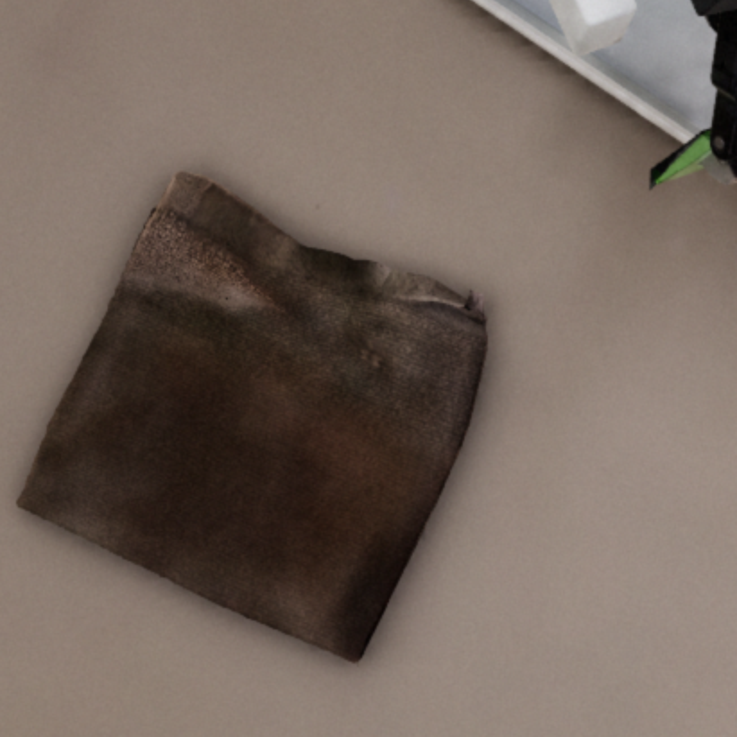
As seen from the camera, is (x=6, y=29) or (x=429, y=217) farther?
(x=6, y=29)

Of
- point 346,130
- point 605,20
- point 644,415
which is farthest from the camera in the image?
point 346,130

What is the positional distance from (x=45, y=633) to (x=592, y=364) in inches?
10.25

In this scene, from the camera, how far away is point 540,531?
693 mm

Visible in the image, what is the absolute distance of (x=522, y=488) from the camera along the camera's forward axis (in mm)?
698

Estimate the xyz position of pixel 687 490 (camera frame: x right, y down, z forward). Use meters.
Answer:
(0.135, 0.052, 0.686)

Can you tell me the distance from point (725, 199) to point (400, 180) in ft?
0.48

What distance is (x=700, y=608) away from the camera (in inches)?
26.57

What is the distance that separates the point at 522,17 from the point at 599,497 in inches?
8.55

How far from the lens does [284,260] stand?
72.1cm

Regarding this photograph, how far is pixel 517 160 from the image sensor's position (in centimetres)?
73.0

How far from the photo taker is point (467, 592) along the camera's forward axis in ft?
2.27

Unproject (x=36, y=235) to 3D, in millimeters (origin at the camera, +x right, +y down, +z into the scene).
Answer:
(-152, -61, 760)

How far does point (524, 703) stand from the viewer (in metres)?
0.68

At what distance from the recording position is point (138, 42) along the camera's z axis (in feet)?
2.54

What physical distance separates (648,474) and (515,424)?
2.39 inches

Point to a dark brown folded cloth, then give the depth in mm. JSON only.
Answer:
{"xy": [241, 361], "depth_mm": 720}

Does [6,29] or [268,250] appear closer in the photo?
[268,250]
